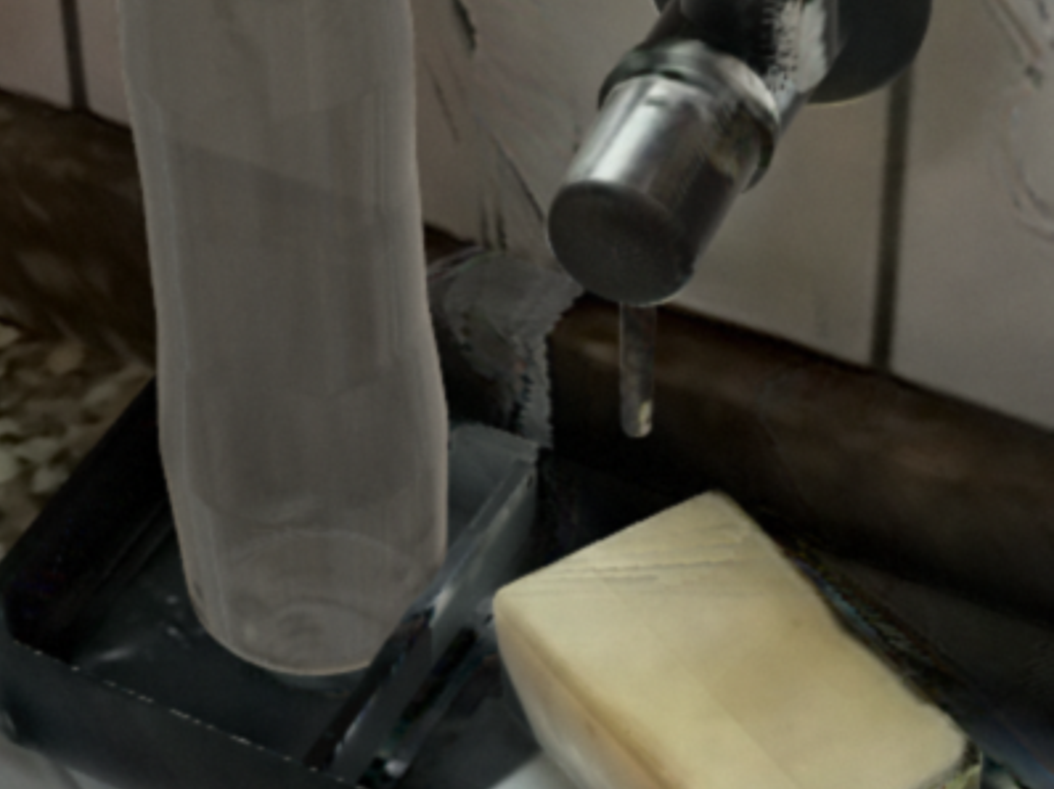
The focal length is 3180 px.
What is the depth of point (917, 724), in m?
0.60
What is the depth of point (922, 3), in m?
0.53
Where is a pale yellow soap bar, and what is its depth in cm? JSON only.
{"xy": [700, 705], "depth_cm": 60.6}
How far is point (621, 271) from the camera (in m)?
0.49
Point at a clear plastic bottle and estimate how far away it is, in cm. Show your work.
Pixel: (268, 387)
Endpoints: (145, 217), (417, 189)
Apparent size = √((417 − 145)² + (217 − 189)²) = 273 px
True size ≈ 5.2 cm
Depth = focal length × true size ÷ apparent size = 3180 × 5.2 ÷ 273 = 60.6 cm
